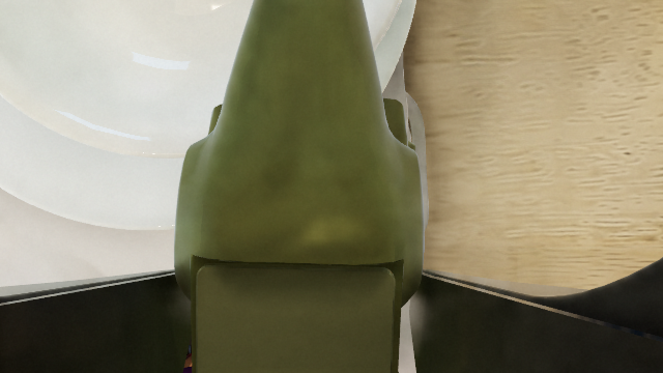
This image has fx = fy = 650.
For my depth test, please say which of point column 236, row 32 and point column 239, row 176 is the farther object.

point column 236, row 32

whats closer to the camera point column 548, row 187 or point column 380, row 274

point column 380, row 274

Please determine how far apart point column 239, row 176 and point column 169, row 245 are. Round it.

around 14 cm

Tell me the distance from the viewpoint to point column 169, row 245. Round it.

around 23 cm

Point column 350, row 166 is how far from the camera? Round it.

around 9 cm

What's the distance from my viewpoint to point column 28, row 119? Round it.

around 21 cm

